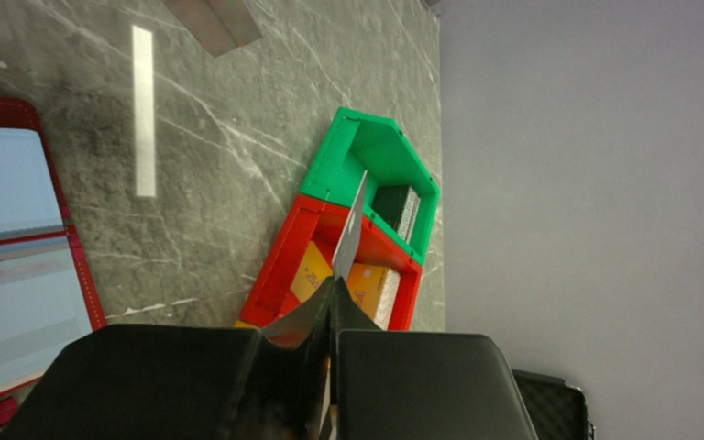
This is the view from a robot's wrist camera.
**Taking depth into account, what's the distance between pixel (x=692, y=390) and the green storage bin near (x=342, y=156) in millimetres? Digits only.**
557

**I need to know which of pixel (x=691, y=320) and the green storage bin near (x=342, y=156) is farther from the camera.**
pixel (x=691, y=320)

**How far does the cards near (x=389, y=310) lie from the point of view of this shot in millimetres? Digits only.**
312

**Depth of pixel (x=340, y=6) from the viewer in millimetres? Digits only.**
343

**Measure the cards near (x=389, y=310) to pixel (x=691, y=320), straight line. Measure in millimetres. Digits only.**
413

